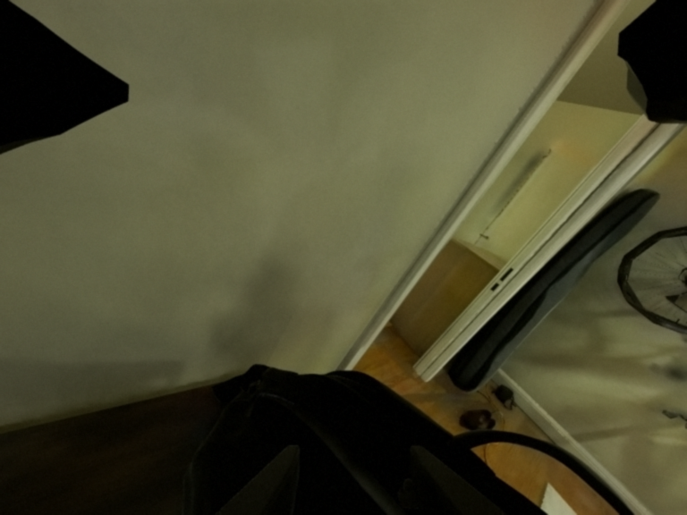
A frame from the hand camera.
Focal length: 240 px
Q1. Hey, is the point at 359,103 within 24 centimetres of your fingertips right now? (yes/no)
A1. No.

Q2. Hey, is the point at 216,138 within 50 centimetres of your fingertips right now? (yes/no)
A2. Yes.

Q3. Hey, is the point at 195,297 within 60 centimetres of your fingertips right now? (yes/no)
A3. Yes.

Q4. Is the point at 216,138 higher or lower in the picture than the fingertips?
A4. Higher.

